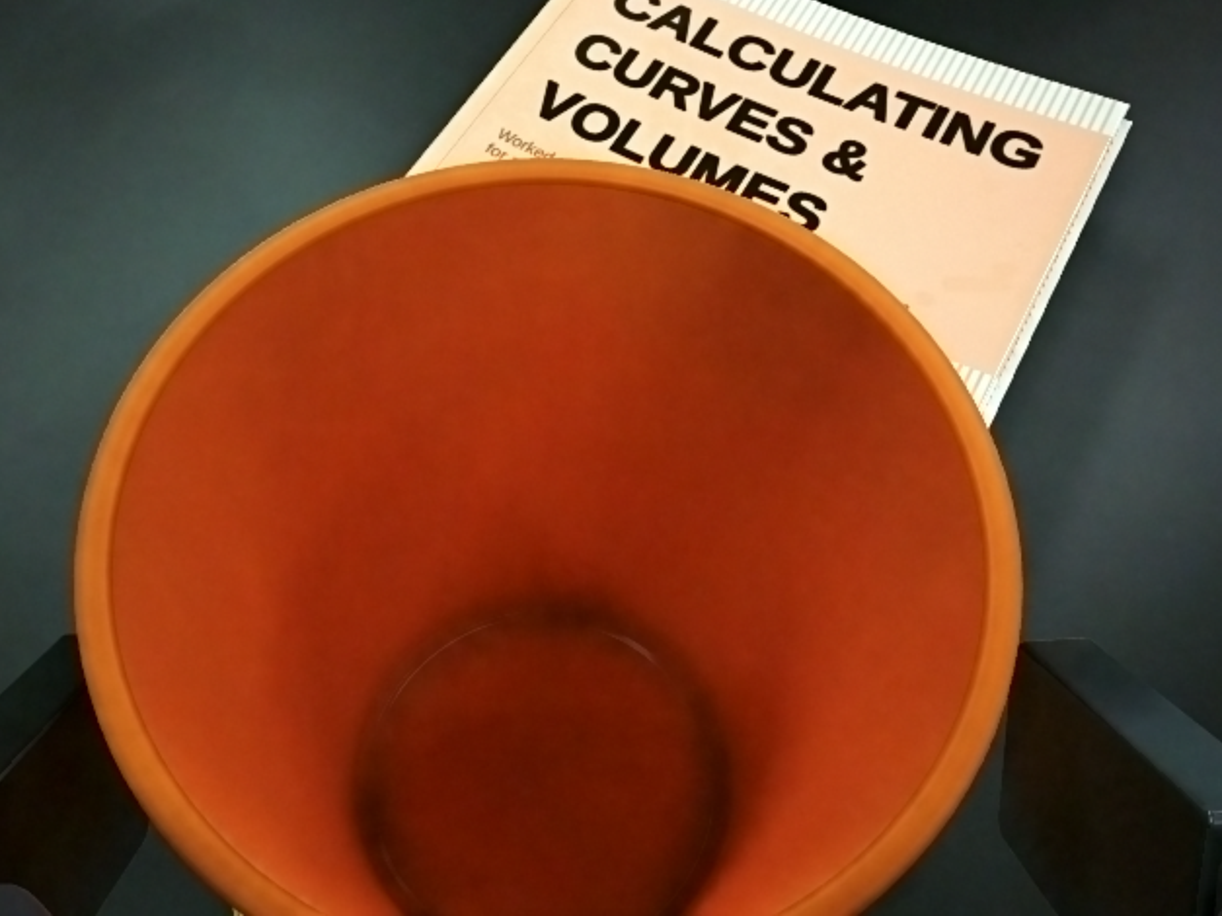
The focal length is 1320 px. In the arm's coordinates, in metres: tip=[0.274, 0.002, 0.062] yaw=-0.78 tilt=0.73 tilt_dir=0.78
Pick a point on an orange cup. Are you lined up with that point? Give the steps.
Orange cup: at (722, 536)
Spot straight below the gripper: (563, 780)
Gap right in the image ≈ 0.019 m
Gap up in the image ≈ 0.020 m
Image right, in the arm's axes = (cos(yaw), sin(yaw)) = (cos(-0.78), sin(-0.78)) = (0.711, -0.703)
Image up, in the arm's axes = (-sin(yaw), cos(yaw)) = (0.703, 0.711)
Move = gap right · image right + gap up · image up = 0.019 · (0.711, -0.703) + 0.020 · (0.703, 0.711) = (0.028, 0.001) m
Goal = tip + move = (0.274, 0.002) + (0.028, 0.001) = (0.302, 0.003) m
Length of the move = √(0.028² + 0.001²) = 0.028 m
Lined up (within 0.02 m)? 0.028 ≥ 0.02, so no
